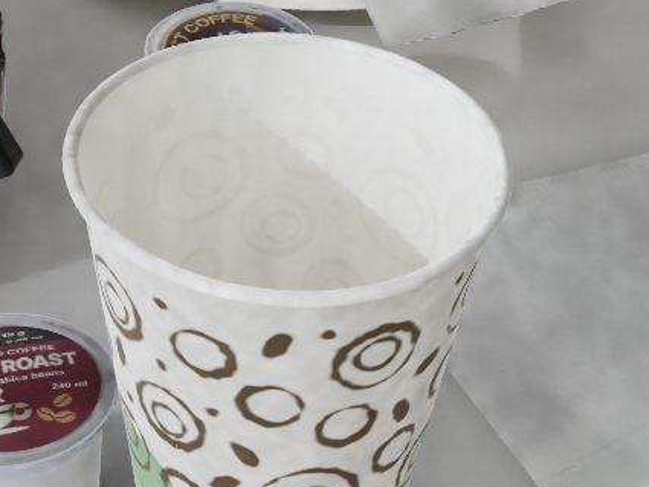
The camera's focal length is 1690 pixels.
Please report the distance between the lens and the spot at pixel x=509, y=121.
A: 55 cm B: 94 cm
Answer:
A
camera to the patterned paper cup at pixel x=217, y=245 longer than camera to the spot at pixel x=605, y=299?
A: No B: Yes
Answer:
A
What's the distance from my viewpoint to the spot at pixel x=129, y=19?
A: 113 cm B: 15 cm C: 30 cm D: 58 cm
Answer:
D
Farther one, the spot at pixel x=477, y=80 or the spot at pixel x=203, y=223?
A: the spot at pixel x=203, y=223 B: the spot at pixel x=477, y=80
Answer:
B
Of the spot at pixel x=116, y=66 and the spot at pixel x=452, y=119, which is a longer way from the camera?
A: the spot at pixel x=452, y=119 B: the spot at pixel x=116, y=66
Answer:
B
